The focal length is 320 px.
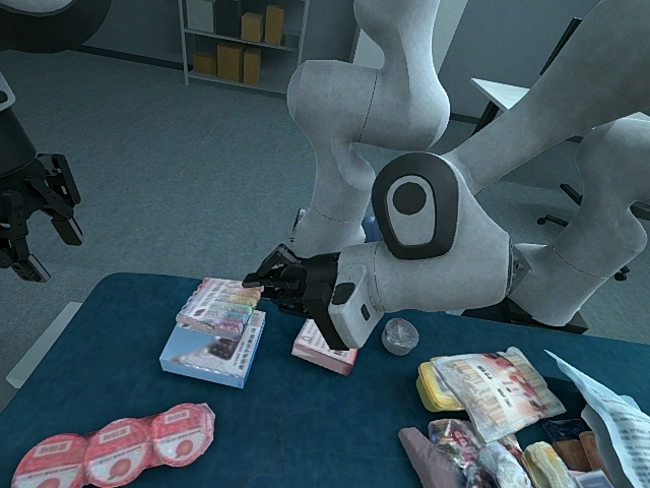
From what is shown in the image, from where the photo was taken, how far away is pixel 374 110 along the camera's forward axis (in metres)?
0.465

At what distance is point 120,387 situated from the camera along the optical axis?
451 millimetres

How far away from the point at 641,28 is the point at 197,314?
0.530 m

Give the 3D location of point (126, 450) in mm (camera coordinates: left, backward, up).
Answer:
(241, -363, -250)

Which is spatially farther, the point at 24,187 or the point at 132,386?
the point at 132,386

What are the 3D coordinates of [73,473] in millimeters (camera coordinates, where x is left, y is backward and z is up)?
(287, -338, -261)

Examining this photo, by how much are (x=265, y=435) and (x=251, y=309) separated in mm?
183

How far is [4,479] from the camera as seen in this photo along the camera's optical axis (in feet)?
1.152

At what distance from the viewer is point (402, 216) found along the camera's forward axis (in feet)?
1.061

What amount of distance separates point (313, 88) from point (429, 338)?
0.502 meters

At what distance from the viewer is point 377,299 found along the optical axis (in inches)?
14.30

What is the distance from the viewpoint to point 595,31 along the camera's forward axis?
27.2cm

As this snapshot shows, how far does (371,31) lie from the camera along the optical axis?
1.419 feet

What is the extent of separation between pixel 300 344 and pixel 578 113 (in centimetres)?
45.7

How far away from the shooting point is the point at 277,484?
1.355ft

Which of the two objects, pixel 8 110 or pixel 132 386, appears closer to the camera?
pixel 8 110

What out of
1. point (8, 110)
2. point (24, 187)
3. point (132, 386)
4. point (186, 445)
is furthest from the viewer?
point (132, 386)
